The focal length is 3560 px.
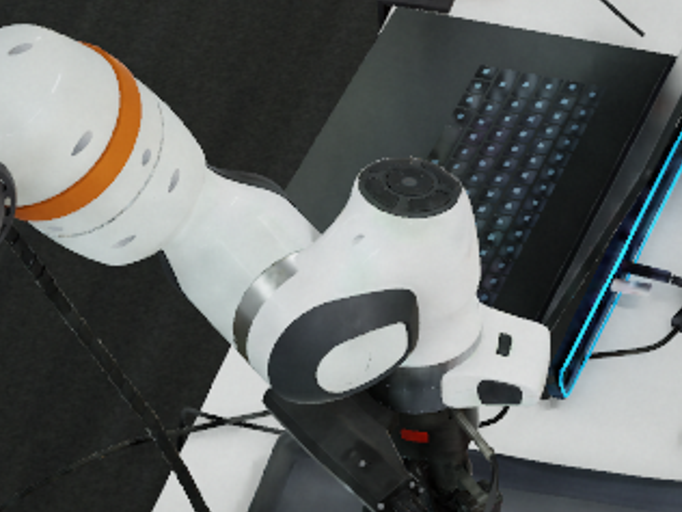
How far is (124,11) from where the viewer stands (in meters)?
4.346

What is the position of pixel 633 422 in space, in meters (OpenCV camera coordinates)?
(0.225, 0.128, 2.730)

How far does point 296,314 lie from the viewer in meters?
2.329

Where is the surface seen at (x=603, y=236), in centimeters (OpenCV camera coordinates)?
(19.2, -1.4, 259.9)

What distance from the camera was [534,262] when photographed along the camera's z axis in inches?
111.32

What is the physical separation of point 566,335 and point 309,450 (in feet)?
1.236

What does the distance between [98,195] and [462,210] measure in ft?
1.058

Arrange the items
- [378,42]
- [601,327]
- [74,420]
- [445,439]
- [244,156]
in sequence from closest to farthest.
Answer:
1. [445,439]
2. [601,327]
3. [378,42]
4. [74,420]
5. [244,156]

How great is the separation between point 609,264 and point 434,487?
361 millimetres

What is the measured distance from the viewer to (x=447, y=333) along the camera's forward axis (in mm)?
2410

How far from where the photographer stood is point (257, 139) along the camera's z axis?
4.157 m

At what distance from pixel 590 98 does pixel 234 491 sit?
1.638 ft

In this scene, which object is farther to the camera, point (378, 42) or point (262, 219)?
point (378, 42)

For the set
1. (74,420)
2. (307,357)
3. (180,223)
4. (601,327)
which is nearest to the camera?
(180,223)

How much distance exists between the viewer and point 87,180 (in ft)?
6.952

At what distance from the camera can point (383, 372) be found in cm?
237.1

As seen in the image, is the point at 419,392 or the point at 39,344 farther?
the point at 39,344

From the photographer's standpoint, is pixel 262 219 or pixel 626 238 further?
pixel 626 238

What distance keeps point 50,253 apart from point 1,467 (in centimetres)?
33.3

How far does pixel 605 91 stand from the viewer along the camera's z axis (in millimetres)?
2974

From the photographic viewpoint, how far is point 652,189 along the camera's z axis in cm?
287.7

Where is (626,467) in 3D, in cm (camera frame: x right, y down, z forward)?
(21.7, 16.0, 269.5)

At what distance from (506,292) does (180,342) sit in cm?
115.6
